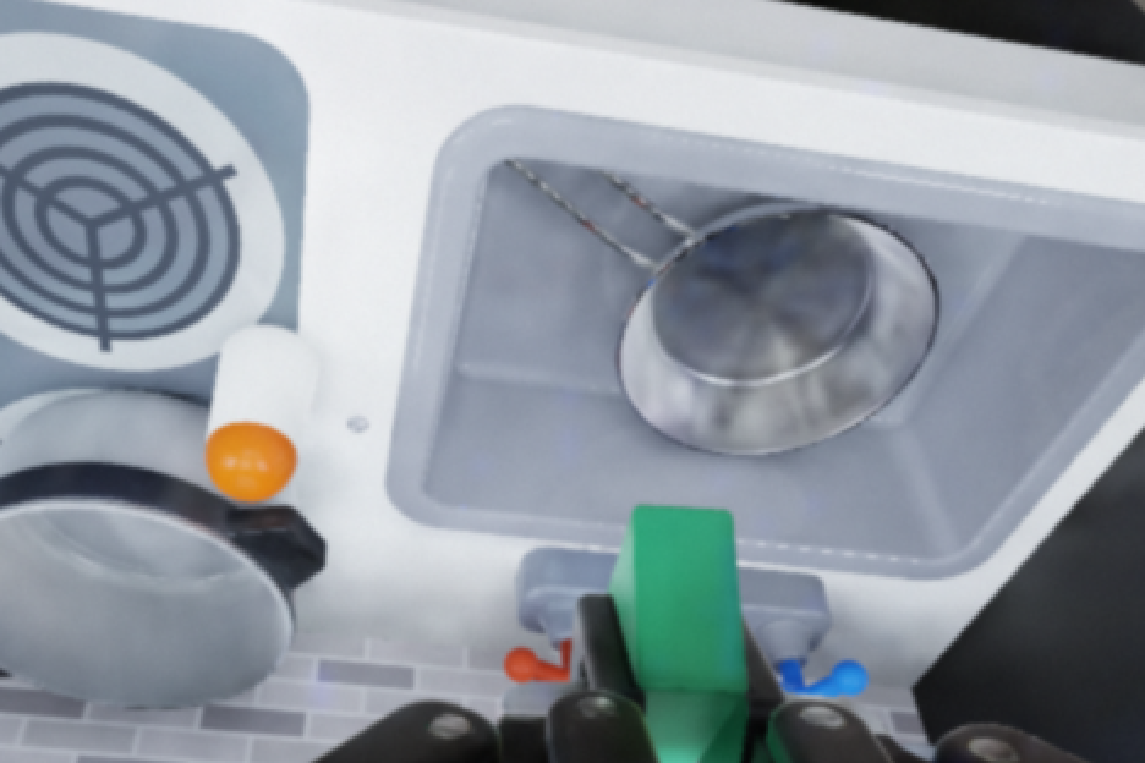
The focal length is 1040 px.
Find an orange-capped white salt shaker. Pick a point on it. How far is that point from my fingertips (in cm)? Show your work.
Where the fingertips would meet: pixel (647, 652), depth ~ 17.2 cm
Orange-capped white salt shaker: pixel (263, 453), depth ~ 31.5 cm
Ahead = object depth - fingertip depth = 31.5 - 17.2 = 14.3 cm
Right of the fingertips ~ -9.2 cm
Down from the fingertips ~ -3.8 cm
Total distance = sqrt(ahead**2 + right**2 + down**2) = sqrt(14.3**2 + (-9.2)**2 + (-3.8)**2) = 17.4 cm
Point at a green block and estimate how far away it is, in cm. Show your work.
Pixel: (652, 585)
Edge pixels: (626, 648), (743, 638)
Size in pixels = sqrt((743 - 626)**2 + (648 - 638)**2) = 117 px
Physical size ~ 1.6 cm
Distance = focal length * physical size / size in pixels = 1040 * 1.6 / 117 = 14.2 cm
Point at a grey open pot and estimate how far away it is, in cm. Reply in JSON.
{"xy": [113, 531], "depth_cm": 42.4}
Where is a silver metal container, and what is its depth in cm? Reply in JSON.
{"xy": [715, 363], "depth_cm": 45.2}
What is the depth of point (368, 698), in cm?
46.3
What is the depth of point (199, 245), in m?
0.327
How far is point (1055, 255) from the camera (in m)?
0.387
